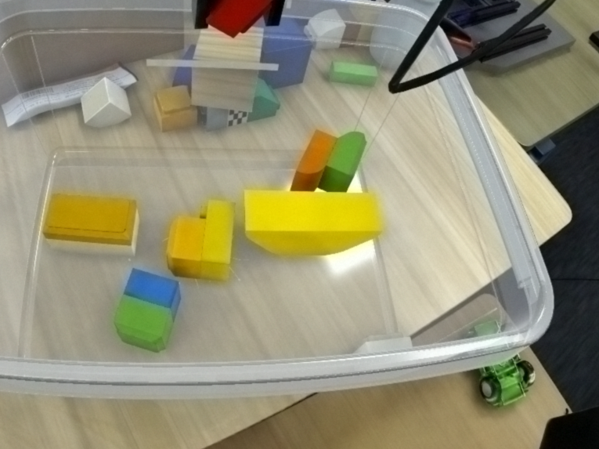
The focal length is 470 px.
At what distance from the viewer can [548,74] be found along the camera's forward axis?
68.1 centimetres

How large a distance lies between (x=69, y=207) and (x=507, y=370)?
449mm

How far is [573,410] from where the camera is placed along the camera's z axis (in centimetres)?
120.9

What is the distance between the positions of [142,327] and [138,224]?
9.3 centimetres

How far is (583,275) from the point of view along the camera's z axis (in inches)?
58.07

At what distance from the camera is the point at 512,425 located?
17.64 inches

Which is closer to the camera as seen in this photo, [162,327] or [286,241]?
[162,327]

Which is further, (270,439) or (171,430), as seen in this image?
(270,439)

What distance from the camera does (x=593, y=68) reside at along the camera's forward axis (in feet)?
2.398

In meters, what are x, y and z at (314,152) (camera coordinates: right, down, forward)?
(0.012, -0.056, 0.363)

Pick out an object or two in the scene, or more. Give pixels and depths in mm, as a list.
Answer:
- long yellow toy block (323, 215): 322 mm
- mustard-yellow block (70, 234): 293 mm
- blue-green block (141, 305): 277 mm

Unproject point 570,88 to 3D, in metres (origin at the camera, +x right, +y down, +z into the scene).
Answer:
(0.461, -0.222, 0.675)

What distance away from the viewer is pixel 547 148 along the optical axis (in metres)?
0.603

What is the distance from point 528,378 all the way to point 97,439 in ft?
1.377

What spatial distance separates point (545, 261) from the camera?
1.474m

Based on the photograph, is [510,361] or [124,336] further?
[510,361]

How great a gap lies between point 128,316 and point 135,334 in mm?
11

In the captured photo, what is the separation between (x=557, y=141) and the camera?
1.815m
